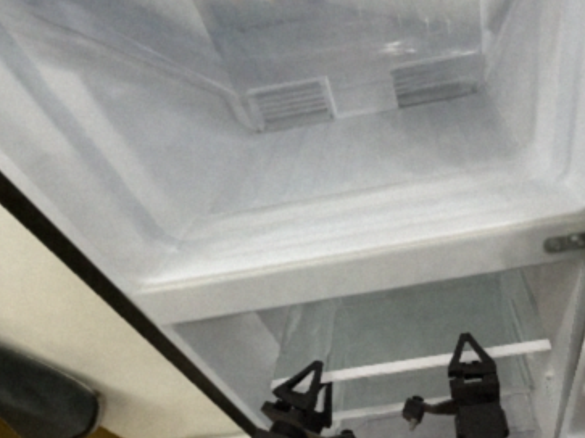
- Find the distance between point (493, 179) and point (245, 198). (Unit: centimetres) No need to be exact.
- 31 centimeters
- ok so point (443, 105) and point (493, 179), which one is further away from the camera in this shot
- Point (443, 105)
- Less than 20 centimeters from the camera: is that where point (574, 395) is?
- No
- For point (7, 404) and point (303, 99), which is farther from the camera?
- Point (7, 404)
- Could you estimate how far point (289, 255) is from the camera, in centimetres? No need to be exact.
- 43 centimeters
- does the camera sit more than 100 centimeters from point (245, 198)
- No
